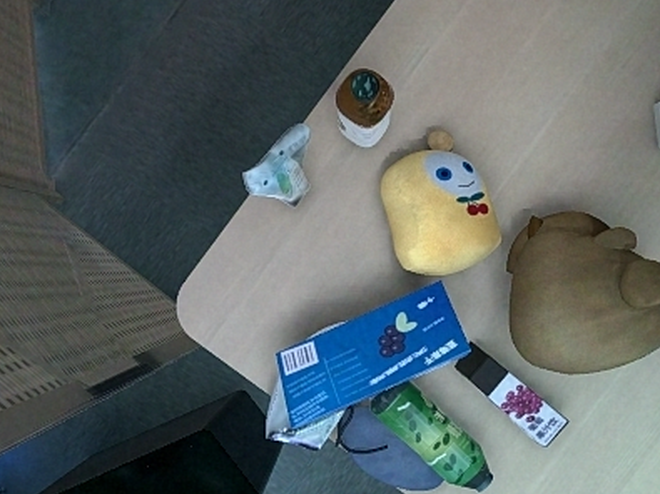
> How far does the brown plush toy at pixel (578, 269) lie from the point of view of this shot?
31.0 in
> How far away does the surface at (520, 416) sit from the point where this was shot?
34.6 in
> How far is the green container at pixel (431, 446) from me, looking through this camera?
34.2 in
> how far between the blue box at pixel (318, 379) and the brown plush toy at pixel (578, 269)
13.2 in
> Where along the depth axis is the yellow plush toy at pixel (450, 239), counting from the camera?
34.1 in
